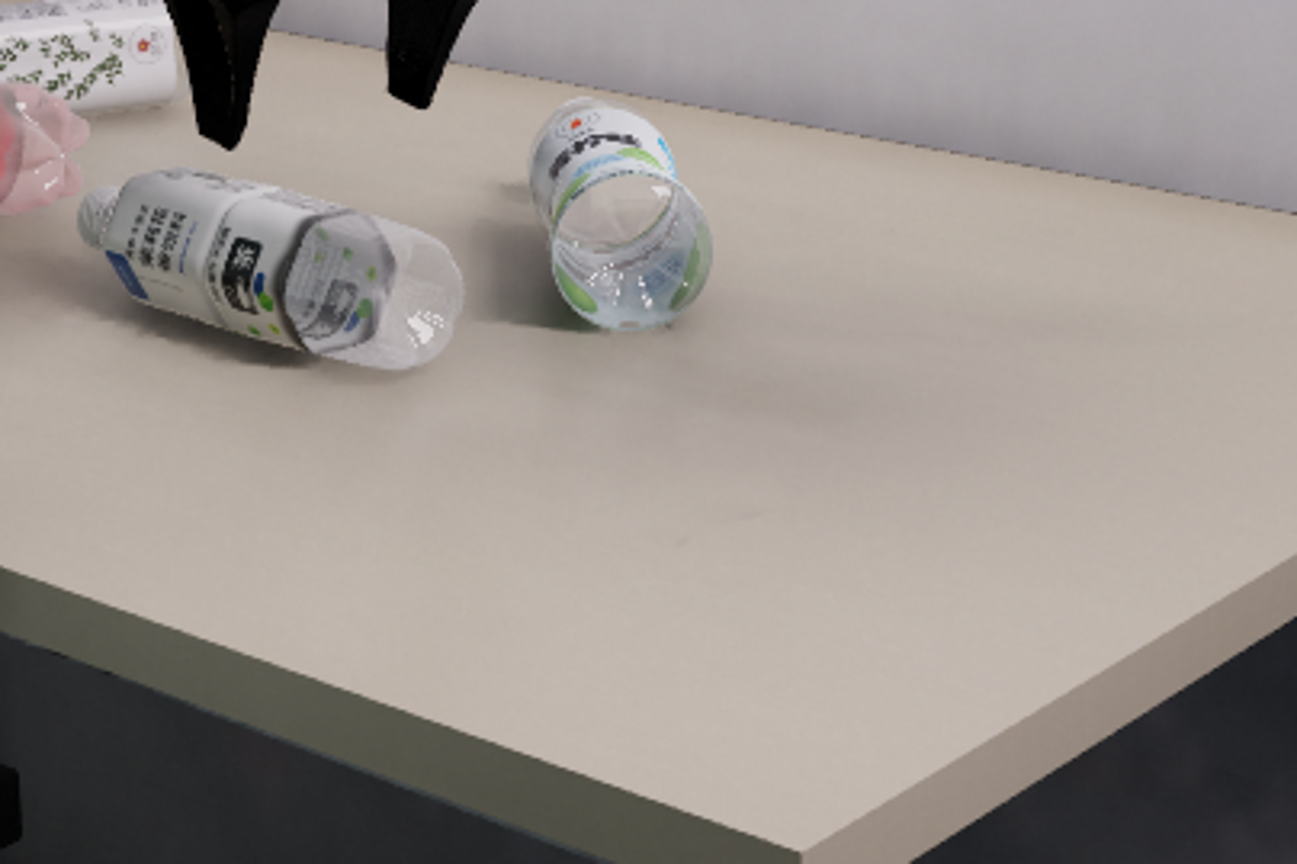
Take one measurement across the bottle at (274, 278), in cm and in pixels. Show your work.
True size ≈ 6.3 cm
Edge pixels: (258, 336), (299, 193)
Apparent size = √((299 − 258)² + (336 − 193)²) = 149 px
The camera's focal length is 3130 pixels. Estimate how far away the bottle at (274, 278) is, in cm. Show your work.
Depth = focal length × true size ÷ apparent size = 3130 × 6.3 ÷ 149 = 132.3 cm
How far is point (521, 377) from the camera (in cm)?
128.3
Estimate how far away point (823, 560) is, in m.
1.084
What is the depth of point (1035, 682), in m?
0.982
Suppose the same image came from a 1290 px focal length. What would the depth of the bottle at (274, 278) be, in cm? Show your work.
Depth = focal length × true size ÷ apparent size = 1290 × 6.3 ÷ 149 = 54.5 cm
